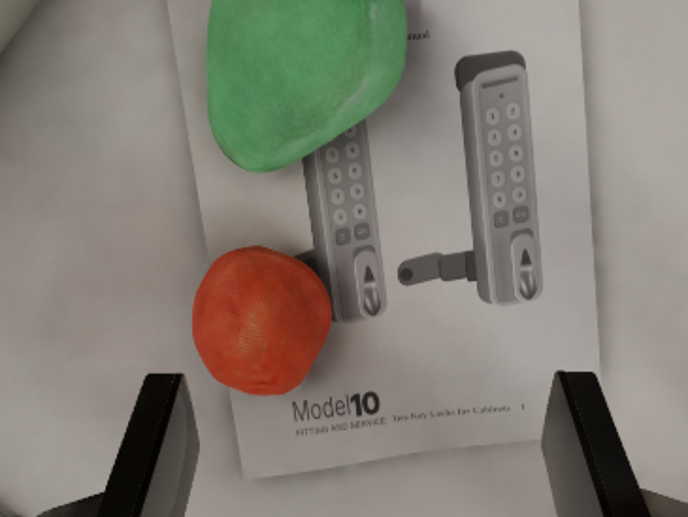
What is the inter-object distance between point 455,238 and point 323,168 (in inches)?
2.30

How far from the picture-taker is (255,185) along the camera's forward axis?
284 millimetres

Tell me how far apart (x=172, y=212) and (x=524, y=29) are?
15.2 centimetres

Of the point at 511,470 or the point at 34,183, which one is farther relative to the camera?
the point at 511,470

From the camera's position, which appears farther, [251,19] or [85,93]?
[85,93]

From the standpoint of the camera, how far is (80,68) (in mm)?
284

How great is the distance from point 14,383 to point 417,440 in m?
0.168

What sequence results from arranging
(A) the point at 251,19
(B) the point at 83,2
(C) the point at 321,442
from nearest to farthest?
(A) the point at 251,19
(B) the point at 83,2
(C) the point at 321,442

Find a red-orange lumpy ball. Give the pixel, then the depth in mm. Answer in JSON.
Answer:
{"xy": [268, 329], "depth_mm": 249}

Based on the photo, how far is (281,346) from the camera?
0.251 meters

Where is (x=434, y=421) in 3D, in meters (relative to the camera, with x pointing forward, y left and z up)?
(0.304, -0.038, -0.068)

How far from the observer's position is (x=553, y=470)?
0.441ft

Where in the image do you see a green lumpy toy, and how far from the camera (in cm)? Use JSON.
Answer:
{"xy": [274, 97], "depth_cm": 22.5}

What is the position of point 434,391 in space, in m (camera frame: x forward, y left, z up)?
(0.302, -0.037, -0.055)

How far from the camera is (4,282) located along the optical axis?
11.84 inches

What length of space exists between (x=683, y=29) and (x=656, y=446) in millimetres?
170

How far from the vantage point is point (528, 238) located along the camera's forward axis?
288mm

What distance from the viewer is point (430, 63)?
27.7cm

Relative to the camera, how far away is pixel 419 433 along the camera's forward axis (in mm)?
305
